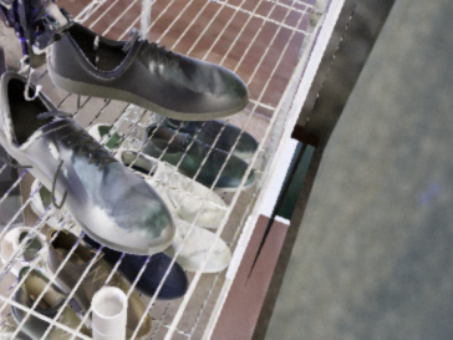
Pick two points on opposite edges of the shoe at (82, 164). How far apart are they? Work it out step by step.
Real span ≈ 9.4 cm
Edges: (51, 200), (100, 144)
Span in pixels = √((100 − 51)² + (200 − 144)²) = 74 px
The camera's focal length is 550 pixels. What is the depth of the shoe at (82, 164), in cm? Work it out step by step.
Depth = focal length × real span ÷ span in pixels = 550 × 9.4 ÷ 74 = 69.9 cm
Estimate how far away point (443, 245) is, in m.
0.381
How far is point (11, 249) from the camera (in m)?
1.251
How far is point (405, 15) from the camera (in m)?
1.067
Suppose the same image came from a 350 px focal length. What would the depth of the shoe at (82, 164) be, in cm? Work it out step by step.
Depth = focal length × real span ÷ span in pixels = 350 × 9.4 ÷ 74 = 44.5 cm
